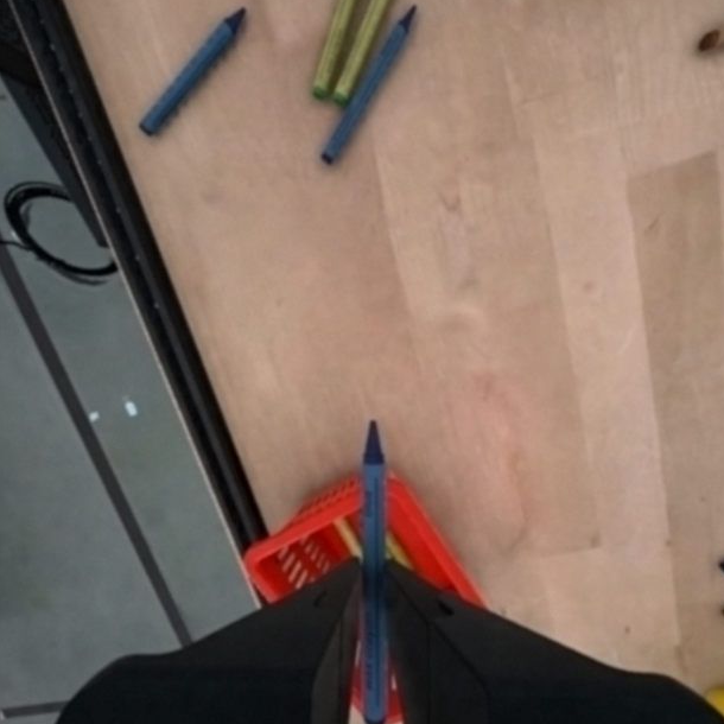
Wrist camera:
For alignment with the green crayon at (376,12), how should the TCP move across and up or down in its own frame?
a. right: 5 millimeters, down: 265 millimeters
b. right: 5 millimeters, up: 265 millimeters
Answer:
b
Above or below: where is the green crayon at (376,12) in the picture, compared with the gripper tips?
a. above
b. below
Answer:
a
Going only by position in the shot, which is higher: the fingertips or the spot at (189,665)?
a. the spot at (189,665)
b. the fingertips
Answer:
b
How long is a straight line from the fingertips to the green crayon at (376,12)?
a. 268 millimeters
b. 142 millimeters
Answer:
a
